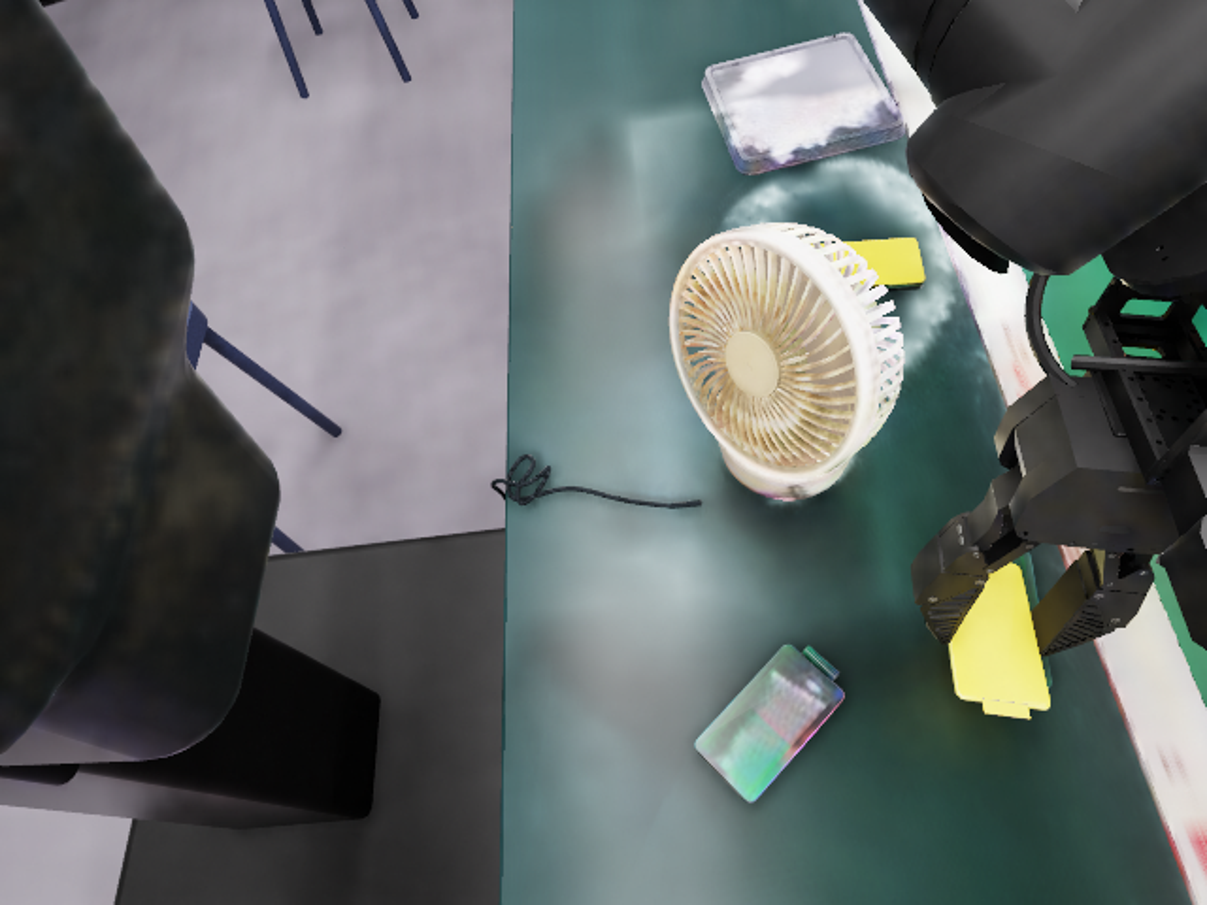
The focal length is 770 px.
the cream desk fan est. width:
12 centimeters
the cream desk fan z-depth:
42 centimeters
